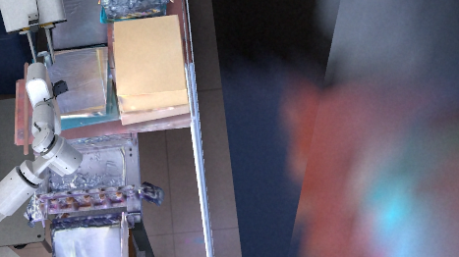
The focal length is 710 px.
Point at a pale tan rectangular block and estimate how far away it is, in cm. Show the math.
Position in the image: (150, 58)
Edge pixels: (115, 58), (181, 52)
Size in pixels = sqrt((181 - 115)^2 + (58 - 52)^2) = 66 px
Actual size ≈ 19.6 cm
Distance = focal length * actual size / size in pixels = 710 * 19.6 / 66 = 210.8 cm
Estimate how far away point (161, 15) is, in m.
2.30
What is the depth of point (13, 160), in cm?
249.7
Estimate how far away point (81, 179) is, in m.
2.12
